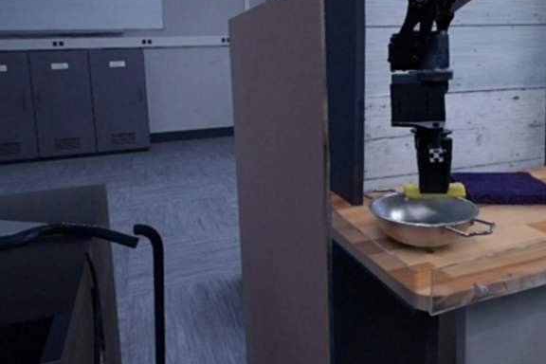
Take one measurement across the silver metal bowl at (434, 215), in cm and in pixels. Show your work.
Physical size ≈ 9.9 cm
Edge pixels: (373, 213), (493, 228)
Size in the image = √((493 − 373)² + (228 − 213)²) = 121 px
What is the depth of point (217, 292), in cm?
155.3
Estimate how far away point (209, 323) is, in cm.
137.0
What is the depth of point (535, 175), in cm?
63.4
